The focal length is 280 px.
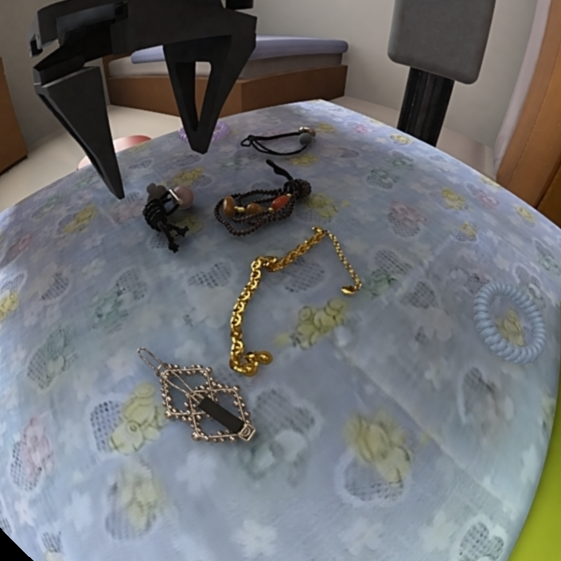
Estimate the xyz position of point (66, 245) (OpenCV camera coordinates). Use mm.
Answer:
(-150, -20, 156)

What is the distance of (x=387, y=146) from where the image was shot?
0.25 metres

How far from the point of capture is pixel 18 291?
0.13 metres

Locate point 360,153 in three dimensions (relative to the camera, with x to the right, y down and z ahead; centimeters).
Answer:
(7.3, -11.7, 23.4)

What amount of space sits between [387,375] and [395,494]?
0.05 metres

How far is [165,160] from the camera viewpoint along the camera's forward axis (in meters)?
0.23

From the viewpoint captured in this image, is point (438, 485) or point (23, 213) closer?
point (438, 485)

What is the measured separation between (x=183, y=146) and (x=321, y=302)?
8.36 inches

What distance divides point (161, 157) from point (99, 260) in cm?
13.1

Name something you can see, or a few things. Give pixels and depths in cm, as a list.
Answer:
- blue spiral hair tie [531, 353]: 9.6 cm
- gold chain bracelet [246, 369]: 10.9 cm
- brown bead jewelry [228, 209]: 16.5 cm
- black cord hair tie [304, 137]: 23.1 cm
- rose gold hair clip [210, 408]: 9.5 cm
- grey bear hair tie [185, 194]: 16.6 cm

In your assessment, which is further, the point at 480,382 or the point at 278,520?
the point at 480,382

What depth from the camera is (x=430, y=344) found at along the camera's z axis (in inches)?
4.57

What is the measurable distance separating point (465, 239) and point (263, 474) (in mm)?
181

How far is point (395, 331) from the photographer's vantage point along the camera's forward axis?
0.398 feet

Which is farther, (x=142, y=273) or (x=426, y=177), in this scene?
(x=426, y=177)

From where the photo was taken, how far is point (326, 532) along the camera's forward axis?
70mm

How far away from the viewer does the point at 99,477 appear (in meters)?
0.08

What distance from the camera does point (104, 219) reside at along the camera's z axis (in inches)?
6.80
